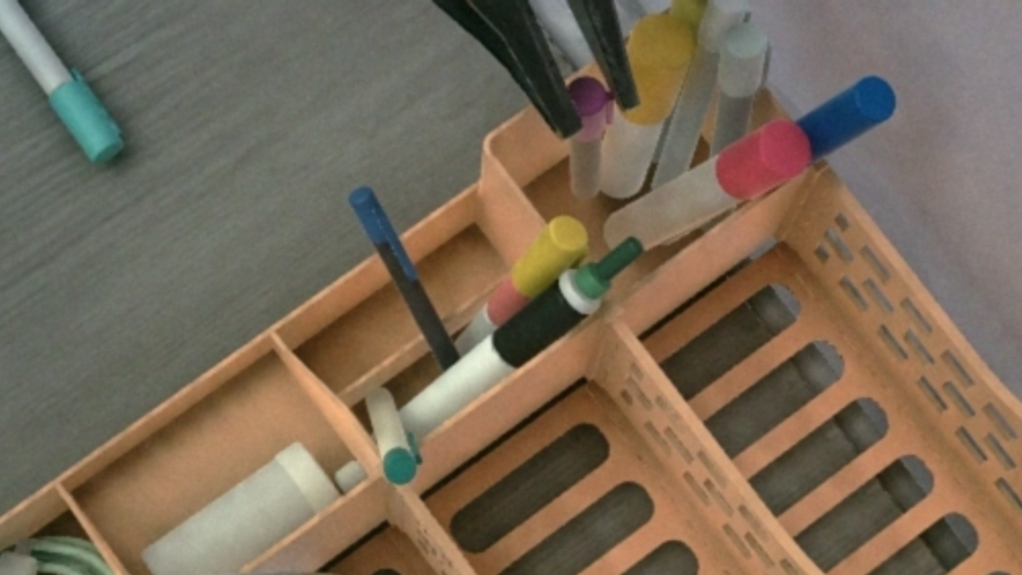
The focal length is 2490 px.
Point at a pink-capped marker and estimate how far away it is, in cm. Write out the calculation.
Position in the image: (788, 158)
Opposite edges: (694, 167), (718, 211)
Apparent size = √((718 - 694)² + (211 - 167)²) = 50 px
Actual size ≈ 1.6 cm
Distance = focal length × actual size / apparent size = 2490 × 1.6 / 50 = 79.7 cm
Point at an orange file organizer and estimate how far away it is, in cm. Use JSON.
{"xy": [337, 372], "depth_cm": 82.0}
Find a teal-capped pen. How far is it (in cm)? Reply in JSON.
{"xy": [96, 119], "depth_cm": 82.0}
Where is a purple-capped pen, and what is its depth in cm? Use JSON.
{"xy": [584, 88], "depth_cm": 65.9}
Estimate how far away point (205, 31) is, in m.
0.841
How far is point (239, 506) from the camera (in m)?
0.761
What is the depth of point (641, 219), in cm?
80.3
